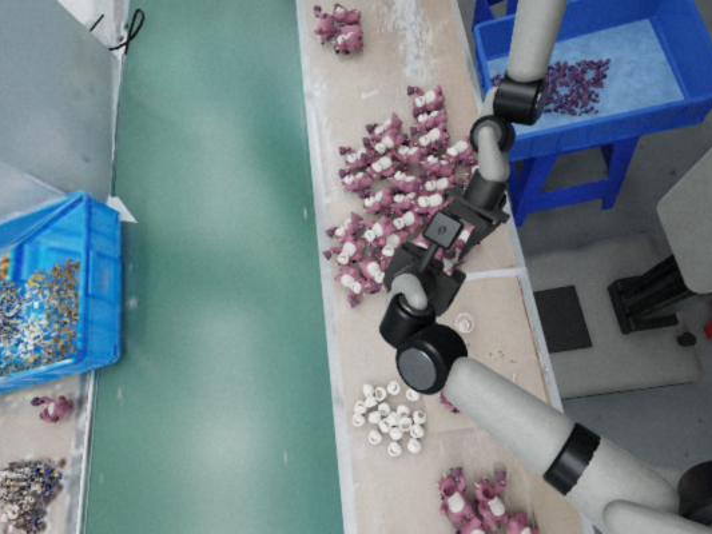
The distance of the faceless toy dragon at <488, 498> from the blue plastic bin at <52, 281> is about 116.7 cm.
The blue plastic bin at <52, 281> has a depth from the camera of 112.1 cm.
In this image, the depth of the point at <640, 322> is roughly 114.4 cm.
Measured from the camera, the farther of the faceless toy dragon at <488, 498> and the point at <295, 427> is the point at <295, 427>.
The distance between the lens and the point at <607, 473> is 33.6 cm.
Of the point at <80, 322> and the point at <158, 162>, nearest the camera position is the point at <80, 322>.
Looking through the camera, the point at <118, 12> is about 140.9 cm away.
